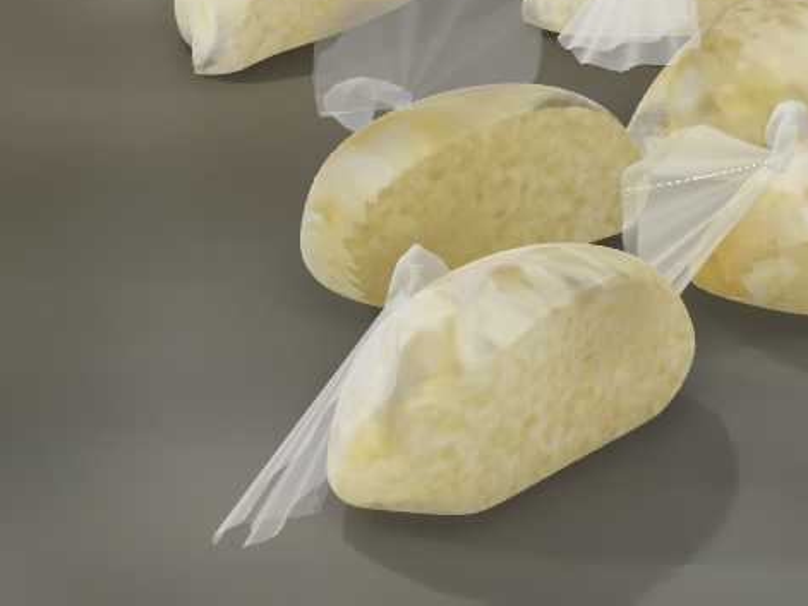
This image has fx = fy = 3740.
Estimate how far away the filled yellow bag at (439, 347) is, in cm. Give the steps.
Real size ~ 8.1 cm
Edge pixels: (425, 249), (464, 514)
Size in pixels = sqrt((464 - 425)**2 + (514 - 249)**2) = 268 px
Depth = focal length * real size / size in pixels = 3740 * 8.1 / 268 = 113.0 cm
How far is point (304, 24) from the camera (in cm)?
139.7
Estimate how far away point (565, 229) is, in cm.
126.6
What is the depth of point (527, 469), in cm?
114.7
